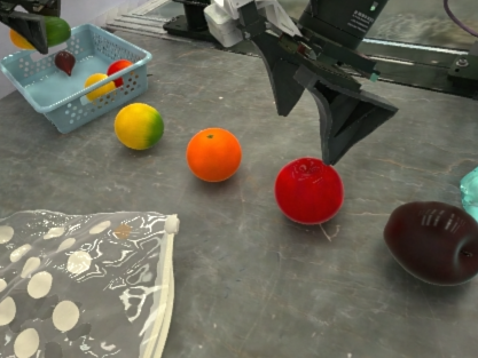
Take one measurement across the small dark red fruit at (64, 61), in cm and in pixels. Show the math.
Physical span ≈ 4.9 cm
Edge pixels: (55, 55), (74, 67)
Span in pixels = √((74 − 55)² + (67 − 55)²) = 22 px
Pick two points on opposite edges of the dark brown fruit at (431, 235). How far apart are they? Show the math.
Physical span ≈ 7.4 cm
Edge pixels: (431, 201), (431, 283)
Span in pixels = 283 − 201 = 82 px
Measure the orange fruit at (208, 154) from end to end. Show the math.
Physical span ≈ 7.3 cm
Edge pixels: (187, 154), (241, 154)
Span in pixels = 241 − 187 = 54 px
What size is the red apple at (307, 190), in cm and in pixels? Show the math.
Physical span ≈ 7.6 cm
Edge pixels: (274, 190), (343, 190)
Span in pixels = 343 − 274 = 69 px
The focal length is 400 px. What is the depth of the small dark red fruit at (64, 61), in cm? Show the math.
Distance from the camera = focal length × physical span / span in pixels = 400 × 4.9 / 22 = 89.1 cm
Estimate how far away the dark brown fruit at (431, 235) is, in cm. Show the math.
Distance from the camera = focal length × physical span / span in pixels = 400 × 7.4 / 82 = 36.1 cm
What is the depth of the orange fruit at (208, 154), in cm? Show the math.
Distance from the camera = focal length × physical span / span in pixels = 400 × 7.3 / 54 = 54.1 cm
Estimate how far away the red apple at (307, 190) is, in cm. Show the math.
Distance from the camera = focal length × physical span / span in pixels = 400 × 7.6 / 69 = 44.1 cm
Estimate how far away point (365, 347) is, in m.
0.359
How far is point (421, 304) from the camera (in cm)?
37.8
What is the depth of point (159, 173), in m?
0.597
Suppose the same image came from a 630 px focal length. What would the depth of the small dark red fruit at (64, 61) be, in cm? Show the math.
Distance from the camera = focal length × physical span / span in pixels = 630 × 4.9 / 22 = 140.3 cm
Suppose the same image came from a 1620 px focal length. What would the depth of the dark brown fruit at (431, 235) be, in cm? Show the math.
Distance from the camera = focal length × physical span / span in pixels = 1620 × 7.4 / 82 = 146.2 cm
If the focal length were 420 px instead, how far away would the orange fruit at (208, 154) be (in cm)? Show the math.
Distance from the camera = focal length × physical span / span in pixels = 420 × 7.3 / 54 = 56.8 cm
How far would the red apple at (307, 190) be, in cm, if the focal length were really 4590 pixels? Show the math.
Distance from the camera = focal length × physical span / span in pixels = 4590 × 7.6 / 69 = 505.6 cm
